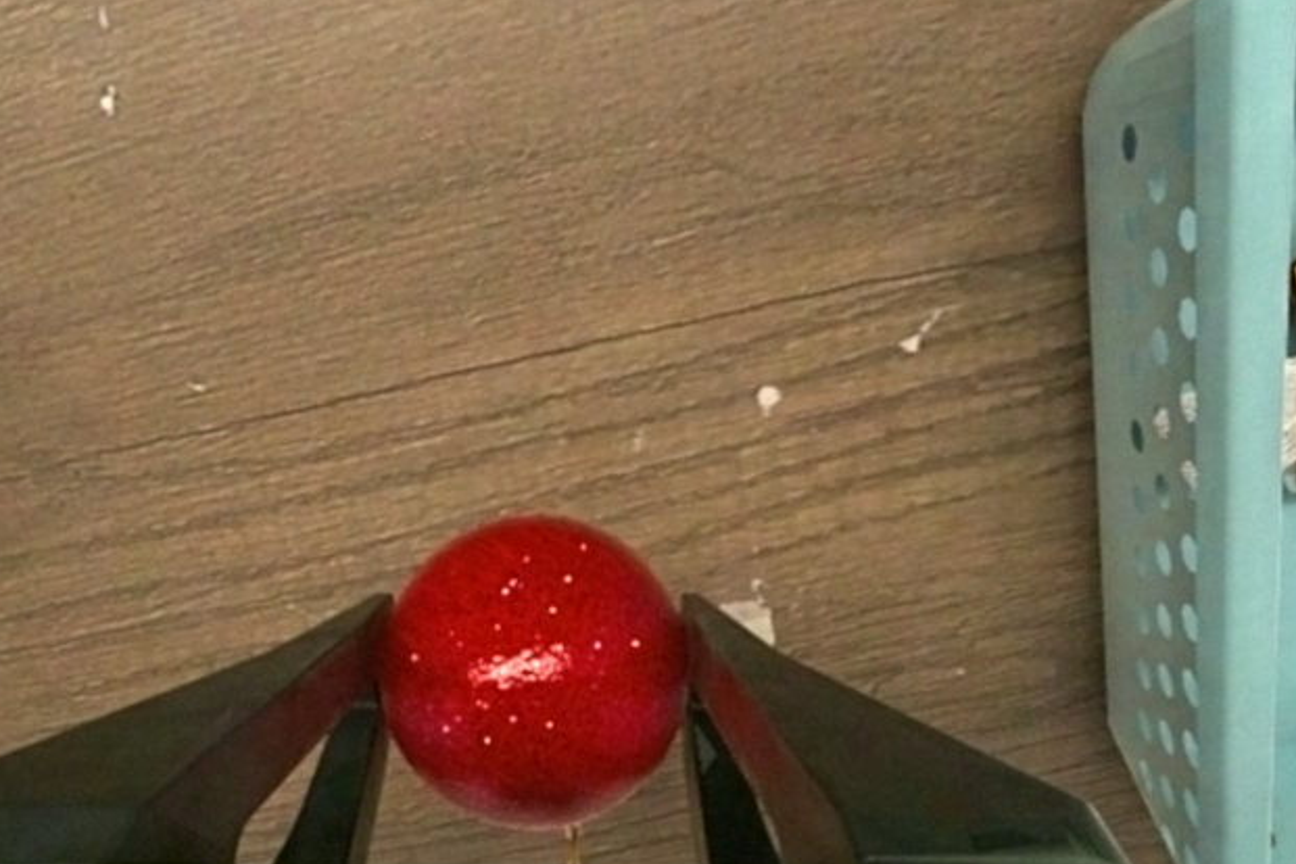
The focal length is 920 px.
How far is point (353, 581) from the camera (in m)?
0.231
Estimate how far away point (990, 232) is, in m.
0.198
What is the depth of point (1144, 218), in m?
0.161
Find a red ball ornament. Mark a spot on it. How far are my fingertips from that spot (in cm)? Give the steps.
Where the fingertips would meet: pixel (536, 631), depth ≈ 14.0 cm
Red ball ornament: pixel (497, 618), depth ≈ 11.2 cm
Ahead = object depth - fingertip depth = 11.2 - 14.0 = -2.8 cm
Right of the fingertips ≈ -0.4 cm
Down from the fingertips ≈ -0.5 cm
Total distance = sqrt(ahead^2 + right^2 + down^2) = sqrt((-2.8)^2 + (-0.4)^2 + (-0.5)^2) = 2.9 cm
